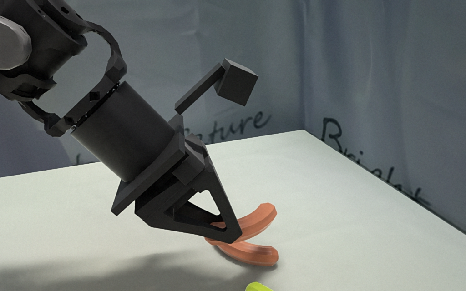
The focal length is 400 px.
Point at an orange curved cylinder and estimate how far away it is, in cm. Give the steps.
Position in the image: (261, 218)
Opposite edges: (247, 215), (259, 233)
Size in the image = √((259 - 247)² + (233 - 215)²) = 22 px
Physical size ≈ 1.9 cm
Depth = focal length × physical size / size in the image = 400 × 1.9 / 22 = 34.5 cm
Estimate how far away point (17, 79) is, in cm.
26.1
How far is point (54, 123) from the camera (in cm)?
29.9
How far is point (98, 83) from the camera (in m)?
0.27
